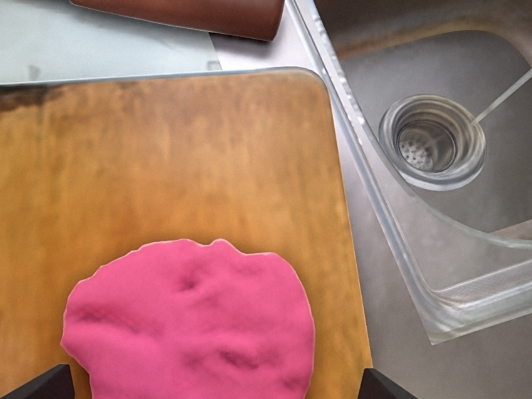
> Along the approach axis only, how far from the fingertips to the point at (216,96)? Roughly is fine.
9 cm.
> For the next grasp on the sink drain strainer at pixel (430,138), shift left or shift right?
That's right.
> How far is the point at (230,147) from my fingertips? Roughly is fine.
About 10 cm from the point at (230,147).
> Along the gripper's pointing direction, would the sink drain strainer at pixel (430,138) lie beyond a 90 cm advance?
No
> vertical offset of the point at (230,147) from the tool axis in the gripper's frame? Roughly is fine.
It's 6 cm up in the gripper's frame.
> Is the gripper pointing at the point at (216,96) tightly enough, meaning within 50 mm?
No
